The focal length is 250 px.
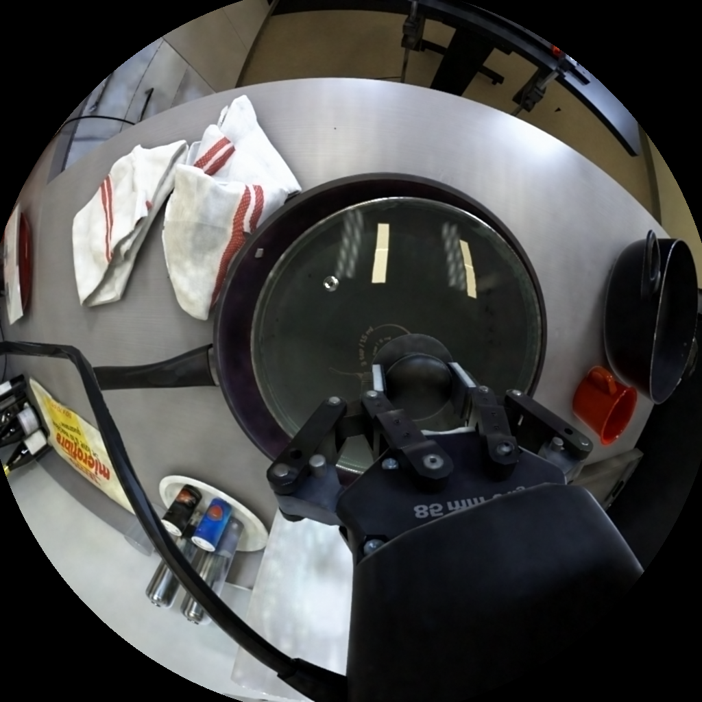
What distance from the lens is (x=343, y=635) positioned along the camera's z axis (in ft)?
0.338

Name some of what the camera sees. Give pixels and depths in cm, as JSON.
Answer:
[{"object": "folded white red striped towel", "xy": [94, 245], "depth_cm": 19.7}, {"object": "crumpled white towel", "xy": [251, 182], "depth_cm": 17.2}, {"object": "black pot", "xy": [630, 318], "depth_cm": 17.4}, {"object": "red mug", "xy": [596, 388], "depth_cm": 23.2}]

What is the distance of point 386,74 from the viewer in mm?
748

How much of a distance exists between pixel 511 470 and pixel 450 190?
0.188 meters

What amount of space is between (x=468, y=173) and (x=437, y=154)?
0.038 metres

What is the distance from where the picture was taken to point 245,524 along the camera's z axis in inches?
14.28

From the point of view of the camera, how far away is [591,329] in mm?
242

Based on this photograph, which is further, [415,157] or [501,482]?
[415,157]

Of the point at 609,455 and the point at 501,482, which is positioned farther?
the point at 609,455

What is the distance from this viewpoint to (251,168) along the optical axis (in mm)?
168

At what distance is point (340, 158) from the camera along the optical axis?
0.651ft

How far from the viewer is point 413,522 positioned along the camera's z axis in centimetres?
5.7

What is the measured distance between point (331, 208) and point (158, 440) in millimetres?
418

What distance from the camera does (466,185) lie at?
0.202 meters

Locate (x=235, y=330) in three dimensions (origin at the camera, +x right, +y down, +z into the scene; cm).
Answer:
(-10.7, -1.9, 21.8)

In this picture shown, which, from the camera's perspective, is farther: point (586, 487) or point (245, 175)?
point (586, 487)

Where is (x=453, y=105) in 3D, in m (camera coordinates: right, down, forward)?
(0.114, -0.274, 0.169)

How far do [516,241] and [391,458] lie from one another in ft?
0.647
